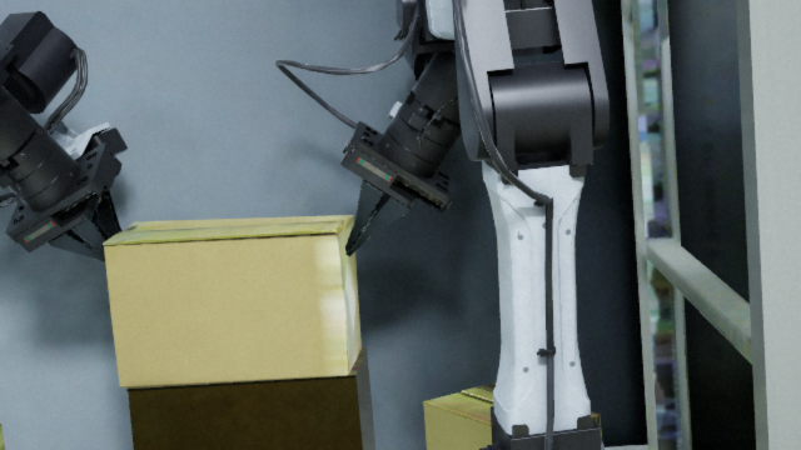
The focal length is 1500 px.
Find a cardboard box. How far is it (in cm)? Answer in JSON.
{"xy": [188, 279], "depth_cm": 130.1}
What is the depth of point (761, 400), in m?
0.976
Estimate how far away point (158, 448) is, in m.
1.326
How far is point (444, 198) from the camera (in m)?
1.282
